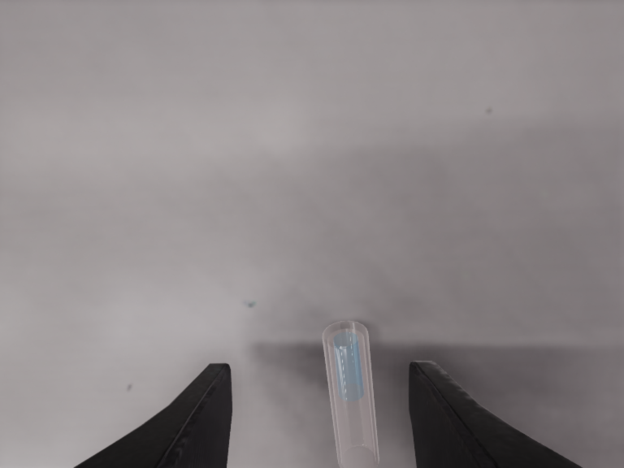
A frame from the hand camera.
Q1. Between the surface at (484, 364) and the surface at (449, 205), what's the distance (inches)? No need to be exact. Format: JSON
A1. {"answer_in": 2}

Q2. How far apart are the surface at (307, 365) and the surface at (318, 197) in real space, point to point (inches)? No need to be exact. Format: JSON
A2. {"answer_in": 2}

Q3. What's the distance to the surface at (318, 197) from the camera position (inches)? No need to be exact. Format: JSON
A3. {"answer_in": 4}

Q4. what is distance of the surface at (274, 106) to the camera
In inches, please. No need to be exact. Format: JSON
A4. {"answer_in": 4}

